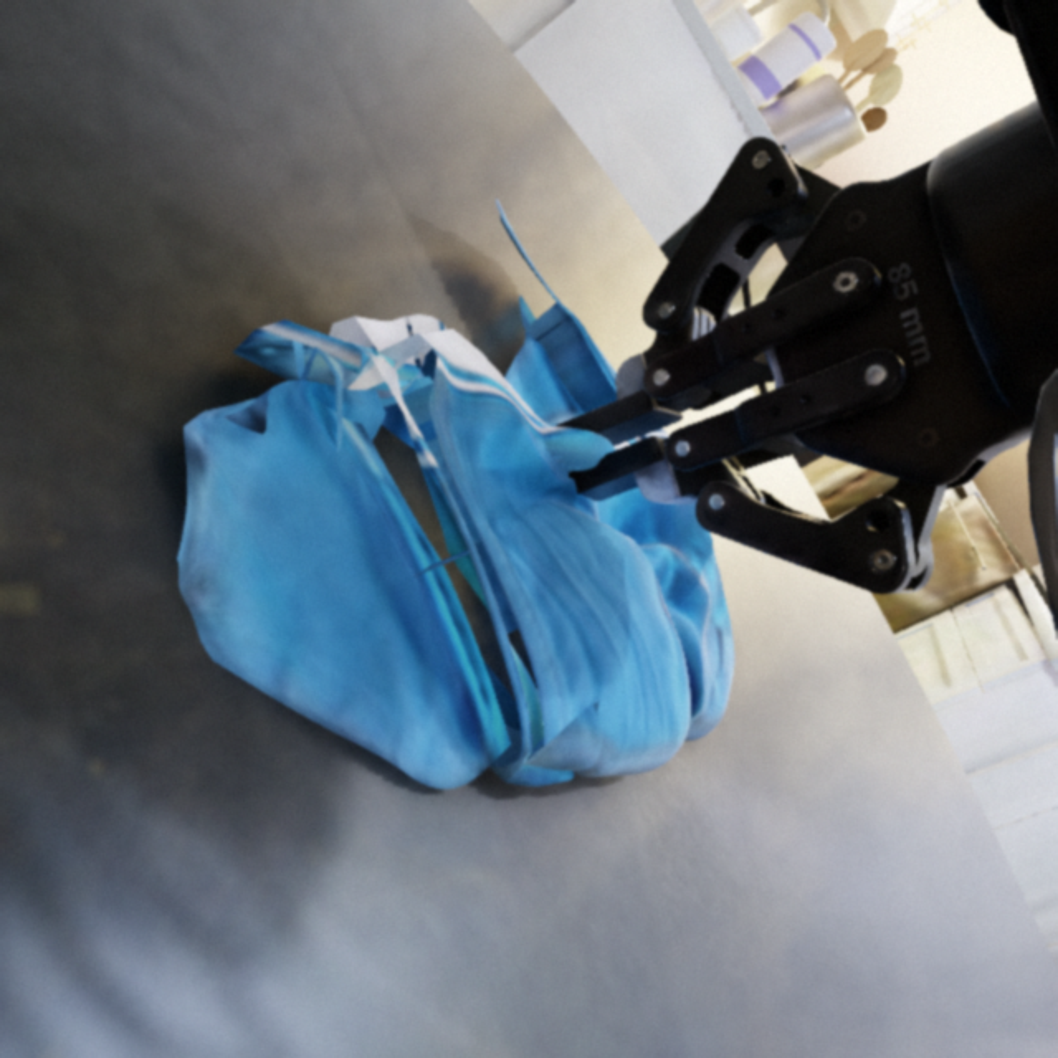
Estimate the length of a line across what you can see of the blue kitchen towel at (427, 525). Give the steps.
Physical size ≈ 12.6 cm
Endpoints: (324, 334), (566, 781)
Apparent size = sqrt((566 - 324)^2 + (781 - 334)^2) = 508 px
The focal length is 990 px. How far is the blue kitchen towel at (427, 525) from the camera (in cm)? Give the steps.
Distance from the camera = focal length * physical size / apparent size = 990 * 12.6 / 508 = 24.6 cm
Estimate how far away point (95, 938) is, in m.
0.137
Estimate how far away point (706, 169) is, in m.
2.128
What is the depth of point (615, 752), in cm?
25.3
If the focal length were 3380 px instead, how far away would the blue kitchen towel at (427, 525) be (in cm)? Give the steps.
Distance from the camera = focal length * physical size / apparent size = 3380 * 12.6 / 508 = 83.8 cm
